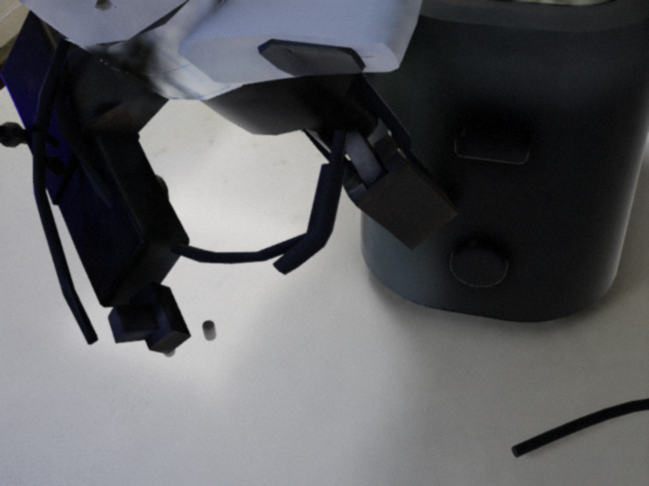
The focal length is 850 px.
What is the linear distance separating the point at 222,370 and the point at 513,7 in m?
0.248

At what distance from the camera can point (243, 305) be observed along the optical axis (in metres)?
0.514

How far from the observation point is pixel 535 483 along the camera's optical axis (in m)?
0.421

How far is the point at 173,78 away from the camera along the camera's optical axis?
0.286m

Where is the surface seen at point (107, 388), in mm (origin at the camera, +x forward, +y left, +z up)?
(476, 121, -81)

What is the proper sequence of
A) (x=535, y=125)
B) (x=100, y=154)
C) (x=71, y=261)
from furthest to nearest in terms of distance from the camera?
(x=71, y=261), (x=535, y=125), (x=100, y=154)

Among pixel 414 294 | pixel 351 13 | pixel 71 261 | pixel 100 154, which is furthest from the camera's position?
pixel 71 261

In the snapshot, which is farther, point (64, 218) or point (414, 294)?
point (414, 294)

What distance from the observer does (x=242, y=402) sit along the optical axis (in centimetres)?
46.4

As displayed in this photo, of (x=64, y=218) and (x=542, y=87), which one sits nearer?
(x=64, y=218)

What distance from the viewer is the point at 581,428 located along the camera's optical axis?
1.421 ft

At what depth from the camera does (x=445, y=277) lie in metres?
0.471

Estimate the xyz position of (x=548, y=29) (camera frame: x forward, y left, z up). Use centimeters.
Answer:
(36.4, -9.6, 9.1)

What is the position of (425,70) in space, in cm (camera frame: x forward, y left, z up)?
(39.1, -4.6, 7.9)

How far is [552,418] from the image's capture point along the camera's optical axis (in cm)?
44.6

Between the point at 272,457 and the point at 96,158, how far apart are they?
0.198 meters

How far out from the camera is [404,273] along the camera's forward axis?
484 millimetres

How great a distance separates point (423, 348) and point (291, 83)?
217mm

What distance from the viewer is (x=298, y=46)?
0.257 metres

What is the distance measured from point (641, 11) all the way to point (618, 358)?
0.195m

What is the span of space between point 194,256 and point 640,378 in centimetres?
27.9

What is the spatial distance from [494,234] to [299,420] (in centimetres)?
14.2

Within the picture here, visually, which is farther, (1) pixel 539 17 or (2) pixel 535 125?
(2) pixel 535 125
